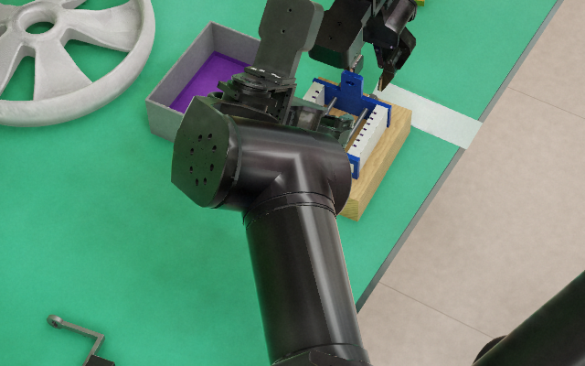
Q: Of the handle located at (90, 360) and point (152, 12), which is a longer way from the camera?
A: Point (152, 12)
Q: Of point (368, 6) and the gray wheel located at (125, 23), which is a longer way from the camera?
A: The gray wheel located at (125, 23)
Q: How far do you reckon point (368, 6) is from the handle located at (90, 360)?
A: 47 cm
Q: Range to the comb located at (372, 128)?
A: 130 cm
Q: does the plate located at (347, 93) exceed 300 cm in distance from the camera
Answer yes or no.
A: No
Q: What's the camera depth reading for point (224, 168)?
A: 89 cm
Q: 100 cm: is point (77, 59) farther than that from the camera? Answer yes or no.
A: Yes
